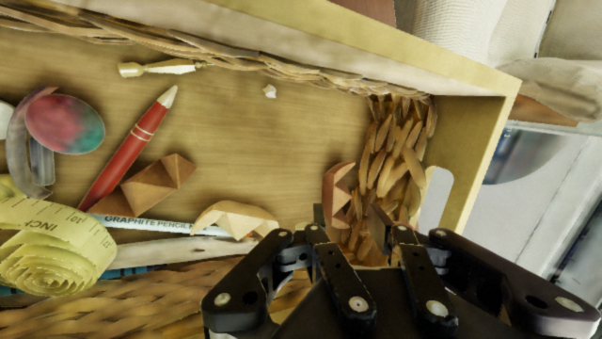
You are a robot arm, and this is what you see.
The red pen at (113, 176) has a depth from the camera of 13.9 centimeters.
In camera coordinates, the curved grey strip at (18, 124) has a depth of 11.6 centimeters.
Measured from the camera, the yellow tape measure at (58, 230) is 11.7 centimeters away.
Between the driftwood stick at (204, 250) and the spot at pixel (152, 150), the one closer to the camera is the spot at pixel (152, 150).
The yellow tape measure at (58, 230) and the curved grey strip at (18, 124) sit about 6.1 centimeters from each other.
